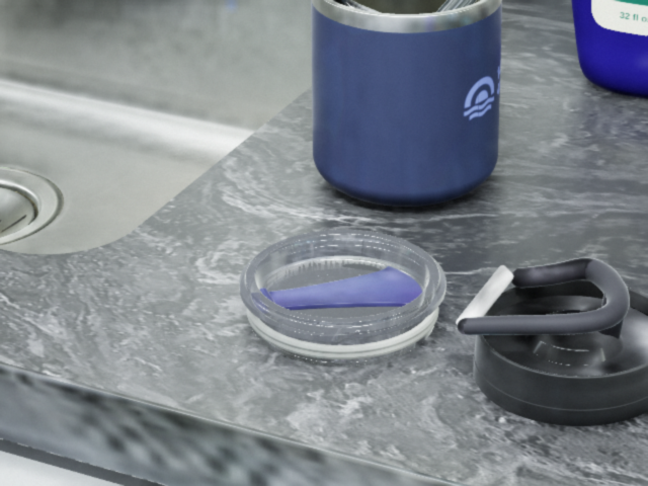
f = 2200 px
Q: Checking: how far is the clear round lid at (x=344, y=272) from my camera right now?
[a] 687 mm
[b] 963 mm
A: b
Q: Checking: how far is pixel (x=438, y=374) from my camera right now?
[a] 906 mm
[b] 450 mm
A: a
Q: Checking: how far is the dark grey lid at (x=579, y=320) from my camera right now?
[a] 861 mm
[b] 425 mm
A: a
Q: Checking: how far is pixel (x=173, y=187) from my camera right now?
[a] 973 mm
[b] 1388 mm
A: b
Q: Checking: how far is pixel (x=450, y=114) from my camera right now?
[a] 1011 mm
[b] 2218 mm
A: a
